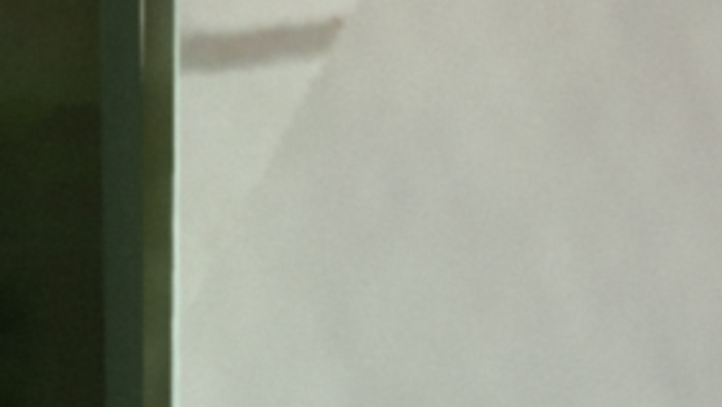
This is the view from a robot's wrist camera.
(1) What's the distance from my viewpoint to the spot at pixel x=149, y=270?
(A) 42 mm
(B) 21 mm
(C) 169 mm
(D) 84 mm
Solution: (D)
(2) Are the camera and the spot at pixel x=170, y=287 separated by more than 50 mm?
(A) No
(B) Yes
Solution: (B)
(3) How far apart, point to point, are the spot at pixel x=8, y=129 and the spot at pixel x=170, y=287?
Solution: 15 mm
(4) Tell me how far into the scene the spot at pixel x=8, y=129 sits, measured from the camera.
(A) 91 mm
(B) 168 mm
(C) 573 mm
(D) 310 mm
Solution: (A)
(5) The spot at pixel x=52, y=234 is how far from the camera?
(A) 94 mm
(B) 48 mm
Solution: (A)
